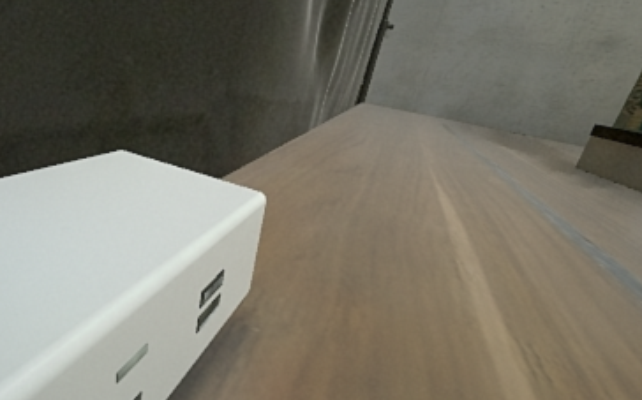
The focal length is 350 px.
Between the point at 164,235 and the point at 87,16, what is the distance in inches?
4.03

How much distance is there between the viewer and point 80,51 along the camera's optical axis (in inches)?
4.54

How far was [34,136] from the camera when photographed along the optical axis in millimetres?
109

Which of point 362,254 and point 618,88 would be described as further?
point 618,88

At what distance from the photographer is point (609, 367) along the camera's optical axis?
187 mm

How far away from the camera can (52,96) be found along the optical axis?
11.0 centimetres

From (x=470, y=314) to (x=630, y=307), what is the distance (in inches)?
4.47

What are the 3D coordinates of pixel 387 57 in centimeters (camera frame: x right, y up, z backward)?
(19.8, 52.6, -134.2)

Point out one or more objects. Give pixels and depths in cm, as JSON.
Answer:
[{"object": "black-lidded white box", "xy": [619, 162], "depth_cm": 71.2}]

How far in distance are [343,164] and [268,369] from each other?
0.988 ft

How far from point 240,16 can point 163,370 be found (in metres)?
0.215

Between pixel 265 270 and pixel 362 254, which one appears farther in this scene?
pixel 362 254

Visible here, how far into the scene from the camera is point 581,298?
24.4 centimetres

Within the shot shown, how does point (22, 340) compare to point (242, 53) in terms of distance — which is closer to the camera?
point (22, 340)

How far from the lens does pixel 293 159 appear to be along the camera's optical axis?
37.3cm

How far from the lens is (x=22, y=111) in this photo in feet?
0.332

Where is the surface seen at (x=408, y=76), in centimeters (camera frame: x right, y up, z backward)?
(26.7, 45.1, -135.2)

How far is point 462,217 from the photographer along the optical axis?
13.00 inches
